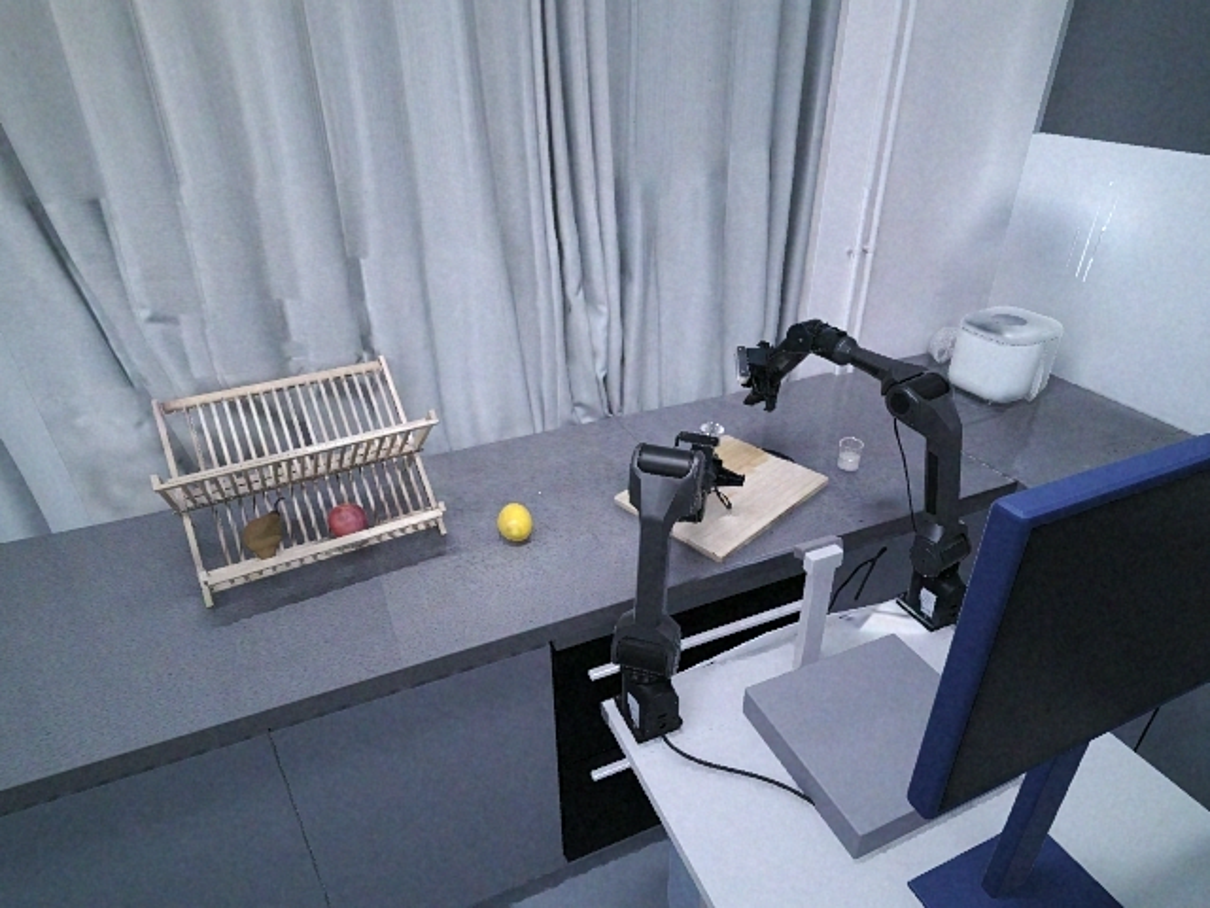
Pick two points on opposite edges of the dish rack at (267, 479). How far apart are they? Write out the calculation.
Actual size ≈ 48.0 cm
Edges: (172, 507), (436, 424)
Size in pixels = √((436 − 172)² + (507 − 424)²) = 277 px
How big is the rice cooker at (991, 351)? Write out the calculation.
Actual size ≈ 33.1 cm
Edges: (935, 332), (1050, 371)
Size in pixels = √((1050 − 935)² + (371 − 332)²) = 121 px
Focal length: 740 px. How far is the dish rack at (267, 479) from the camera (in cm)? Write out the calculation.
Distance = focal length × actual size / size in pixels = 740 × 48.0 / 277 = 128.2 cm
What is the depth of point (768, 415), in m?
1.861
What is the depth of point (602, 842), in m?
1.629
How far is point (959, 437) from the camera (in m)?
1.221
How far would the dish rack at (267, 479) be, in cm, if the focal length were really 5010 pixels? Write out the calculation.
Distance = focal length × actual size / size in pixels = 5010 × 48.0 / 277 = 868.2 cm
